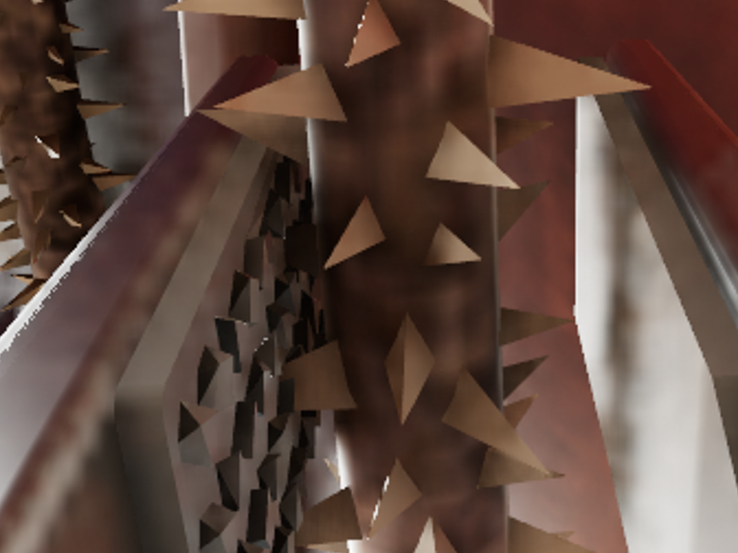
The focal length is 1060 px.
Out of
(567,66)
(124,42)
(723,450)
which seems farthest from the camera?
(124,42)

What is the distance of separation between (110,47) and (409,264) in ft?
0.44

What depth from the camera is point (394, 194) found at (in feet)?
0.21

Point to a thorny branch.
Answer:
[47,86]

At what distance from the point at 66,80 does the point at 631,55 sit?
117 mm

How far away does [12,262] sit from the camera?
0.19 meters

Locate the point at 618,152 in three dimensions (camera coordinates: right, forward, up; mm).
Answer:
(16, 65, 8)

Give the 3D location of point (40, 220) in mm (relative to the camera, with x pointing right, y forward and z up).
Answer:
(-56, 187, 10)

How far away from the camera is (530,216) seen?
120 mm

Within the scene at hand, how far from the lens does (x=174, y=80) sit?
0.17 metres

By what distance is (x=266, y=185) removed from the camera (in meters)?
0.07

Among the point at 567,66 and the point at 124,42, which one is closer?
the point at 567,66

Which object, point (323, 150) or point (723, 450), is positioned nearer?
point (723, 450)

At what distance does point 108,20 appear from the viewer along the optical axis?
0.18m

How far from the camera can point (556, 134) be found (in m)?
0.11

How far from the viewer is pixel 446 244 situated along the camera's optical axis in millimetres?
63

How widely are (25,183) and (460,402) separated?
0.436ft
